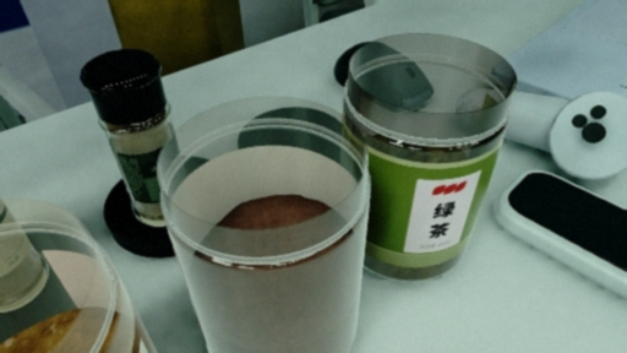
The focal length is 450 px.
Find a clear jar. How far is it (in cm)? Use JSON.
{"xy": [416, 136], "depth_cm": 19.9}
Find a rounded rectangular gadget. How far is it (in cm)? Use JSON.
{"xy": [563, 228], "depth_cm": 27.7}
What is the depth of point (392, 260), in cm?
25.4
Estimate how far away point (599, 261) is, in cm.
26.1
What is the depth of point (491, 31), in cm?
52.7
